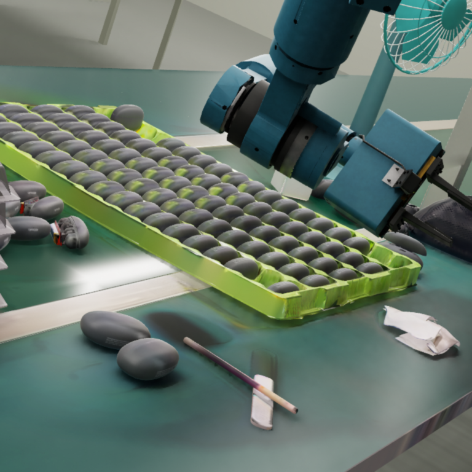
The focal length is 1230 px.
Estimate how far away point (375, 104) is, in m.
2.10
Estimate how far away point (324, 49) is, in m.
1.20
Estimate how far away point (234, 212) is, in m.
1.62
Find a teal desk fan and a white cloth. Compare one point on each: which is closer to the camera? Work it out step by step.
Teal desk fan: pixel (427, 18), depth: about 196.6 cm
White cloth: pixel (417, 331), depth: about 148.5 cm
Comparison: 148.5 < 196.6
Answer: white cloth
